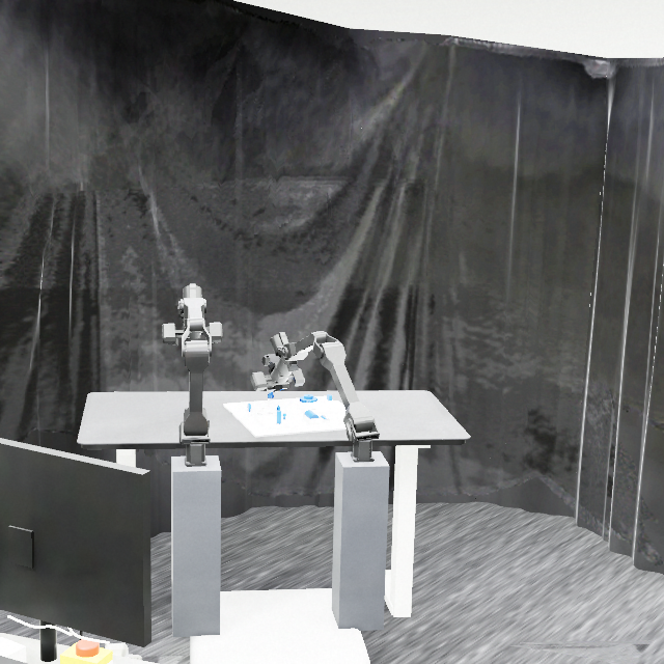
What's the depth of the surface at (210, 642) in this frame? ~3.56 metres.
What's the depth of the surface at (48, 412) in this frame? ~4.57 metres.
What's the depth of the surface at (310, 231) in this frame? ~5.10 metres.
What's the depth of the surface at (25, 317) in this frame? ~4.41 metres.
